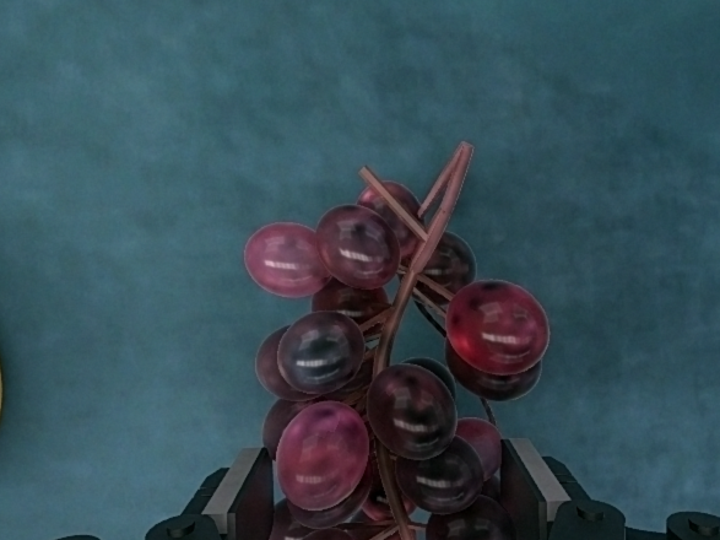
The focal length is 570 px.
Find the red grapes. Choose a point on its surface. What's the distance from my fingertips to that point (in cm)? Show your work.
Where the fingertips would meet: at (387, 482), depth ~ 14.7 cm
Red grapes: at (364, 246), depth ~ 12.2 cm
Forward = object depth - fingertip depth = 12.2 - 14.7 = -2.5 cm
Right of the fingertips ~ -0.4 cm
Down from the fingertips ~ -6.1 cm
Total distance = sqrt(forward**2 + right**2 + down**2) = sqrt((-2.5)**2 + (-0.4)**2 + (-6.1)**2) = 6.6 cm
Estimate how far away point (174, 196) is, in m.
0.191
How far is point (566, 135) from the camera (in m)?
0.195
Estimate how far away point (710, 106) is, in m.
0.196
